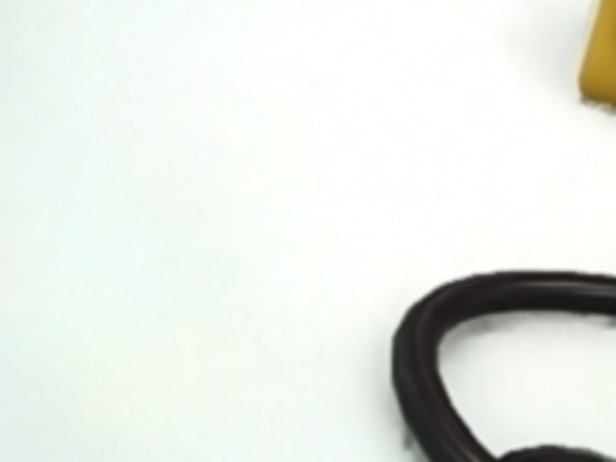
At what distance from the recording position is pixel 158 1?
0.735 feet

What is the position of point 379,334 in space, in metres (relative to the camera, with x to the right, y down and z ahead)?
(0.008, 0.012, 0.141)

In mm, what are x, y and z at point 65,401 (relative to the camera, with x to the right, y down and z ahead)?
(-24, 17, 123)

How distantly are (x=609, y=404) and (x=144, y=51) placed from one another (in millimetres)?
104

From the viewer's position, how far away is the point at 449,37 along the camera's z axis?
0.768 ft

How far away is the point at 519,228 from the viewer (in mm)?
170

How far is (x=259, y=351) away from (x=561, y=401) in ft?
0.114

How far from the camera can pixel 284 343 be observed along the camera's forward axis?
0.450 ft

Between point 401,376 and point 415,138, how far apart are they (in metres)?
0.071

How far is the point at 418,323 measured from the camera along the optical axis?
133 mm

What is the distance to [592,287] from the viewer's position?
5.83 inches

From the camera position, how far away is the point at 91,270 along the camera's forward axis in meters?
0.144

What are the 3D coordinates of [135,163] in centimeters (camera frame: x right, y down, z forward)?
(-2.3, -0.9, 16.9)

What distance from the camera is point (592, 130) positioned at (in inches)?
8.09

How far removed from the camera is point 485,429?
0.420 ft
